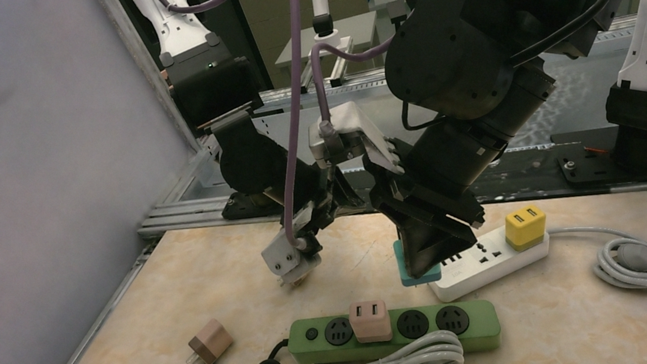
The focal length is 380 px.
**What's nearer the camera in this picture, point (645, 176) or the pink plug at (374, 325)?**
The pink plug at (374, 325).

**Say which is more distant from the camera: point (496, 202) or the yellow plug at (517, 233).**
Point (496, 202).

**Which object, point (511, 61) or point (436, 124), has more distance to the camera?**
Point (436, 124).

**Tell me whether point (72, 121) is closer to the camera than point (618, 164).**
No.

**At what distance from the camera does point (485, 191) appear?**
Around 616 millimeters.

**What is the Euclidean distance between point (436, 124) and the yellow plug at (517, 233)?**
Around 240 millimeters.

